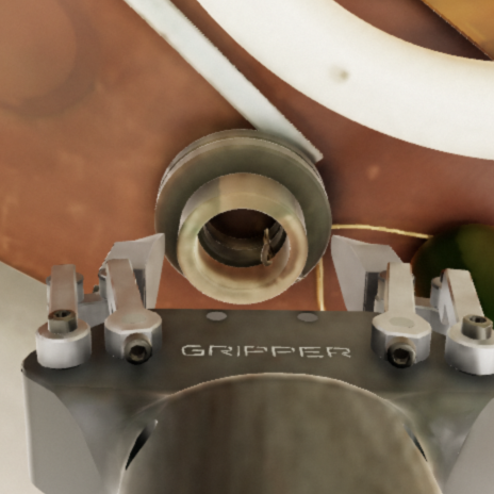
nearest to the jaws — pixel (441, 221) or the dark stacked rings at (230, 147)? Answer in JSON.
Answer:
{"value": "dark stacked rings at (230, 147)"}
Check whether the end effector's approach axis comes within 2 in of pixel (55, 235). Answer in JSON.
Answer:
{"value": false}
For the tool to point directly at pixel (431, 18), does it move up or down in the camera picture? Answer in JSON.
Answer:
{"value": "up"}
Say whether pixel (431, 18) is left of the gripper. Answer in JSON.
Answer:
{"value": false}
